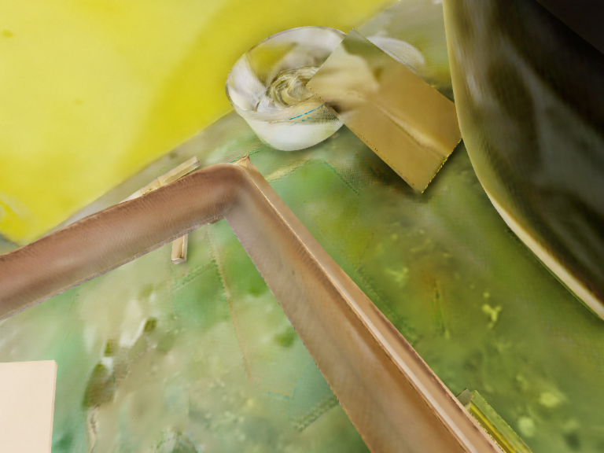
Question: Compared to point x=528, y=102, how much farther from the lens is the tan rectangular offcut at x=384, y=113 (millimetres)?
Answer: That's about 97 mm.

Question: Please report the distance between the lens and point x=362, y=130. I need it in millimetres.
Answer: About 204 mm from the camera.

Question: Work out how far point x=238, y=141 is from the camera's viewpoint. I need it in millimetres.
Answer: Roughly 274 mm from the viewpoint.

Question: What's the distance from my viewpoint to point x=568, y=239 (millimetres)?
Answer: 123 mm from the camera.

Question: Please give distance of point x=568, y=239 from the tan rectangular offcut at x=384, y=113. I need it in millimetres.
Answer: Looks like 114 mm.

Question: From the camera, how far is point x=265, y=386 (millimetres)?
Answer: Around 164 mm.

